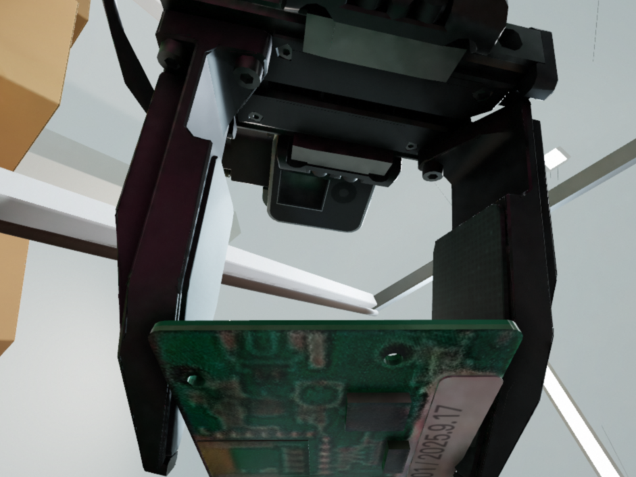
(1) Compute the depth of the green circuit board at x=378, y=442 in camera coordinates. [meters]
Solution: 0.056 m.
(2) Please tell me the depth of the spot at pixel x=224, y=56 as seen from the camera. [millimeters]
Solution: 65 mm.
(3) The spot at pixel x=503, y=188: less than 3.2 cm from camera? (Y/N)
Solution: N.
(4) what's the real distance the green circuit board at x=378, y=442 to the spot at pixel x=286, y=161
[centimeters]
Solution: 7.6 cm.
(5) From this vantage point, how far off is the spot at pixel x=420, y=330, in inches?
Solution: 1.6 in.
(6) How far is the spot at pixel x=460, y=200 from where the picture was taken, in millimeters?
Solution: 88 mm.
